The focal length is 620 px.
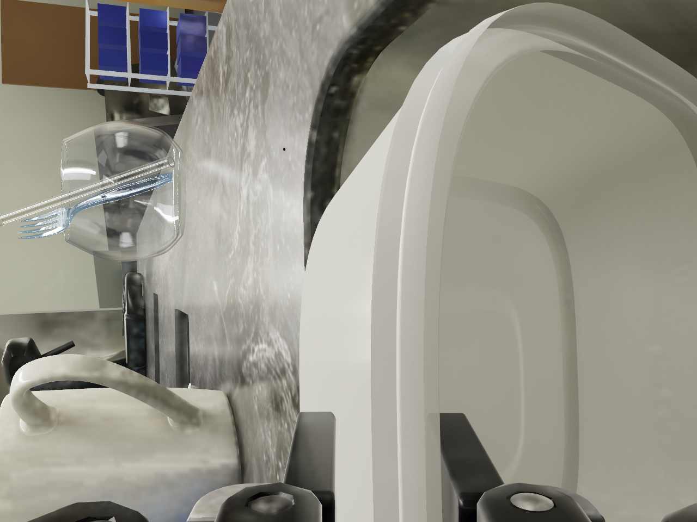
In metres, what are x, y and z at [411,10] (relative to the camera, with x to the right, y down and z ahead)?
(0.015, -0.058, 0.142)

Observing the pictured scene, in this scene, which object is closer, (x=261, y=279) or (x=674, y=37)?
(x=674, y=37)

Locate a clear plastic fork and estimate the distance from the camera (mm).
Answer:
[54,213], 581 mm

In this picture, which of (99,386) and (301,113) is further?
(99,386)

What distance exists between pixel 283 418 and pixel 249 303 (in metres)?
0.071

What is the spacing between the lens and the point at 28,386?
0.270 m

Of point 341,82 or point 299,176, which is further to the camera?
point 299,176

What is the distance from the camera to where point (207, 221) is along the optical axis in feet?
1.366

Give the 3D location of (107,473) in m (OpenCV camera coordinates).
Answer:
(-0.110, 0.097, 0.282)

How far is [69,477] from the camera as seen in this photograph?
0.907 feet

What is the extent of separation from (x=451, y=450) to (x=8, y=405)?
269 mm

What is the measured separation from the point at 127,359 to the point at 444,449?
1.390 m

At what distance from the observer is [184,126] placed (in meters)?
0.540

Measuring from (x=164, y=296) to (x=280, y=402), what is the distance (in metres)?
0.627

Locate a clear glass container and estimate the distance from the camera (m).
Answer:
(121, 166), 0.497 m

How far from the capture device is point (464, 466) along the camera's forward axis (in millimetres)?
89

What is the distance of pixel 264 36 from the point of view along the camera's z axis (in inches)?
9.71

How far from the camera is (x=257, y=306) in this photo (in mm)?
270

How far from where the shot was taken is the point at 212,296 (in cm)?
40.1
